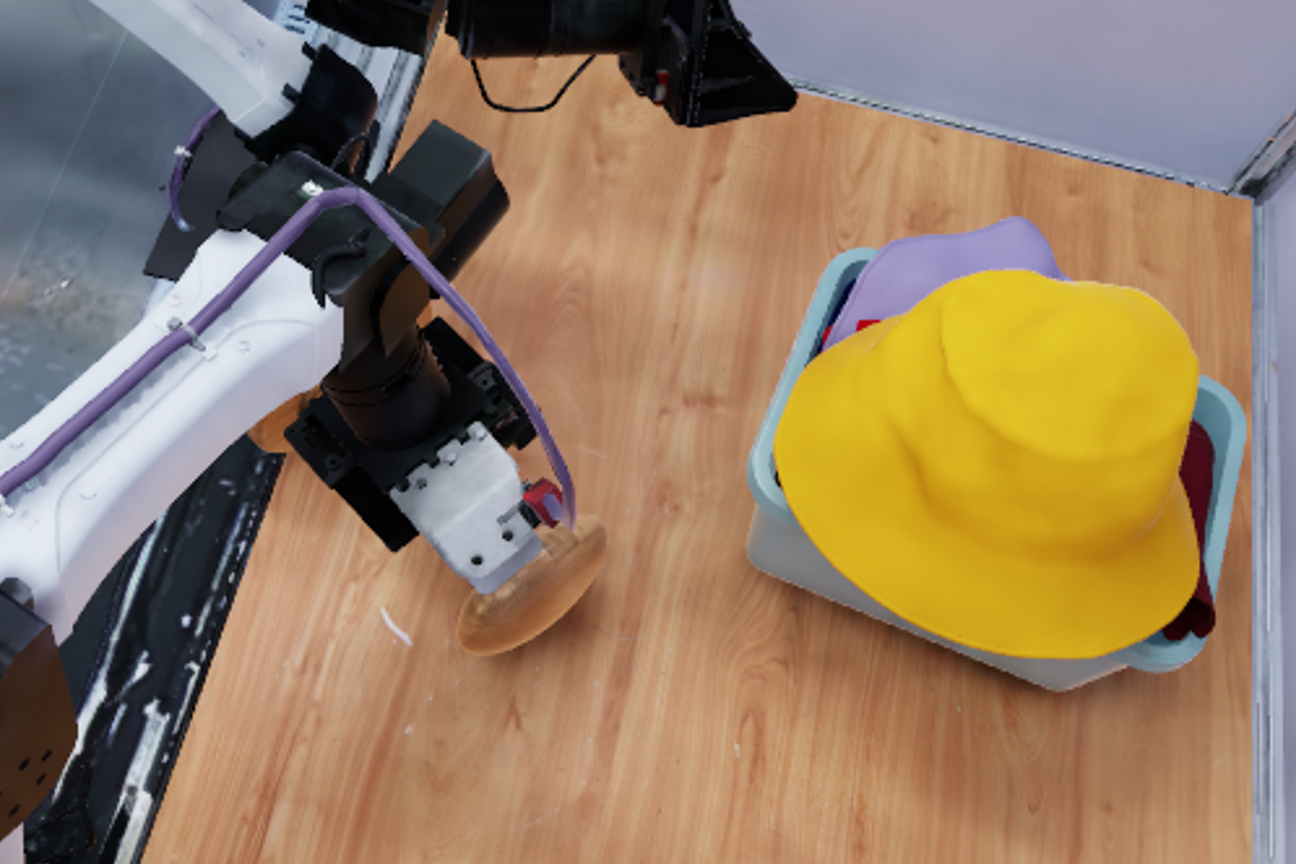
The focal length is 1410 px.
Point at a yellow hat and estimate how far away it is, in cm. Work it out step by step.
Position in the image: (1013, 474)
Edges: (776, 464), (1181, 464)
Span in pixels = 1181 − 776 = 405 px
Real span ≈ 21.8 cm
Distance = focal length × real span ÷ span in pixels = 1410 × 21.8 ÷ 405 = 75.9 cm
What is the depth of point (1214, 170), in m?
1.279
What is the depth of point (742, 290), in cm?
110.2
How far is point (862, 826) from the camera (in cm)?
92.2
